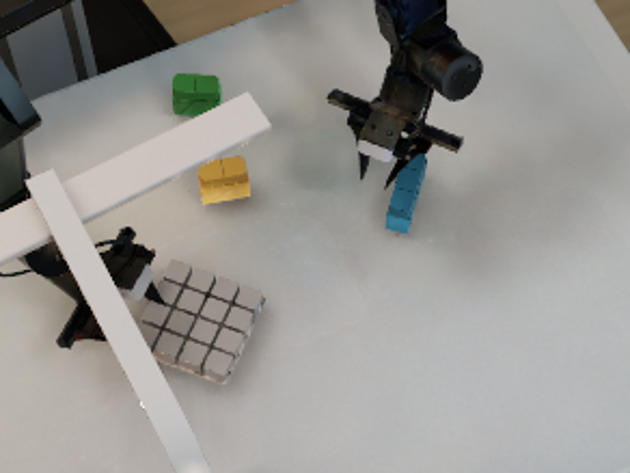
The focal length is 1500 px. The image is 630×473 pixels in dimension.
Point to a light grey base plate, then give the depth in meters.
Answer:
(214,333), 1.832 meters

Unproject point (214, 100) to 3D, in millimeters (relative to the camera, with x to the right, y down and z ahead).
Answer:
(-131, -178, 1981)

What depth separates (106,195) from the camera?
1385mm

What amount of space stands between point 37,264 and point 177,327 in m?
0.222

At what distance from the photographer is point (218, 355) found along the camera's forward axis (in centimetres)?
181.7

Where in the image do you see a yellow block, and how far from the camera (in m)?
[225,171], 1.910 m

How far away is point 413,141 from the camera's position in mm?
1757

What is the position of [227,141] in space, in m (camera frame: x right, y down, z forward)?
(-0.081, -0.089, 1.412)

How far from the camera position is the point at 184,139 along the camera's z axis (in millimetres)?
1413

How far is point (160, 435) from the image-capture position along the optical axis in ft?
4.196

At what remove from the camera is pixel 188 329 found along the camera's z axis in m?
1.834

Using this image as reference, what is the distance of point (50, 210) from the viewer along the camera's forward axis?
1.367 m

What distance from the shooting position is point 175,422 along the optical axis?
128.1 centimetres
